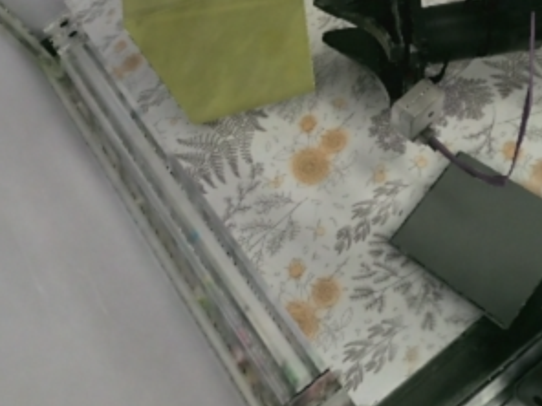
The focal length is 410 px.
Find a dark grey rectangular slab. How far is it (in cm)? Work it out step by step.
Pixel: (471, 233)
Edge pixels: (446, 286), (517, 184)
Size in the image = √((517 − 446)² + (286 − 184)²) = 124 px
Real size ≈ 12.7 cm
Depth = focal length × real size ÷ size in the image = 410 × 12.7 ÷ 124 = 42.0 cm
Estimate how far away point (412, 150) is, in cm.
46.0
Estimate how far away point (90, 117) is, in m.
0.632
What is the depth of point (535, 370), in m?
0.348
